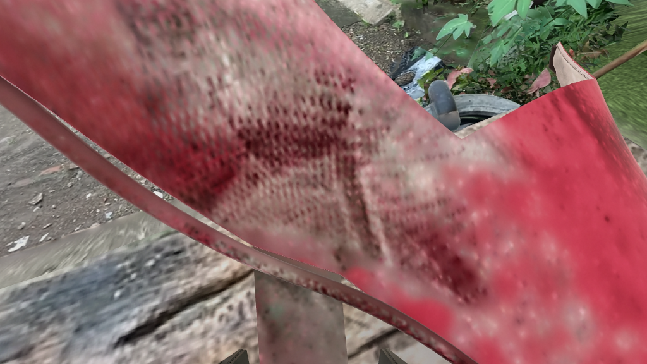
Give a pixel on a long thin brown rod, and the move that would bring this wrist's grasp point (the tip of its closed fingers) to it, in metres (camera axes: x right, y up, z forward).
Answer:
[618,61], offset (0.712, 0.355, 0.454)

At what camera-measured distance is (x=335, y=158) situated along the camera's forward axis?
77mm

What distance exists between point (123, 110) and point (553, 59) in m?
0.228

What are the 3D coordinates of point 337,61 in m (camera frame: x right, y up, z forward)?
(0.005, 0.039, 0.074)

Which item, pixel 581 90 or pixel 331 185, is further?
pixel 581 90

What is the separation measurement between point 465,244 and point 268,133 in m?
0.079

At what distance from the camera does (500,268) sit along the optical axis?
0.082m

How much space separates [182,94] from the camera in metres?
0.064

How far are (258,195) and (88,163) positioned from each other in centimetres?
4.6

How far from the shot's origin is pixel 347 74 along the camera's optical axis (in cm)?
7.4

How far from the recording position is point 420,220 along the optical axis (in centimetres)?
8.1

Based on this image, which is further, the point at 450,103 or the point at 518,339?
the point at 450,103

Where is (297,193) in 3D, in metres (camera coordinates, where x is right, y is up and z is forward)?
(-0.009, -0.004, 0.078)

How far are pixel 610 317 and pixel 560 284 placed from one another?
0.85 inches

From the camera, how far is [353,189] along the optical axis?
3.11 inches

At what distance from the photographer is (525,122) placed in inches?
3.60

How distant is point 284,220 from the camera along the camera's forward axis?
79mm

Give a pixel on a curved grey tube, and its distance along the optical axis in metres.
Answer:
(441,97), 0.622 metres
